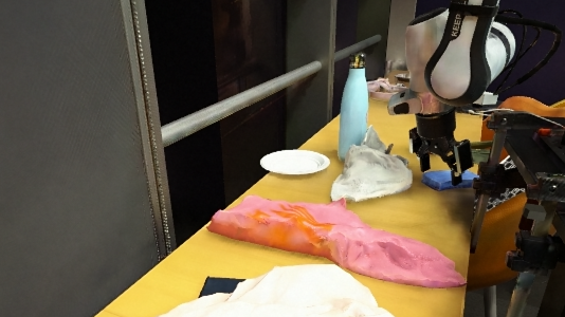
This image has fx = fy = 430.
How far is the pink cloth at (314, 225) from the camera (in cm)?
69.1
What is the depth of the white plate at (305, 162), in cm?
106.3
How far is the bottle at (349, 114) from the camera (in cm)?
100.8
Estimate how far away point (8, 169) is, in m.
0.508
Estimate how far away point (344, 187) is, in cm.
95.2
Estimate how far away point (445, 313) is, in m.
0.583
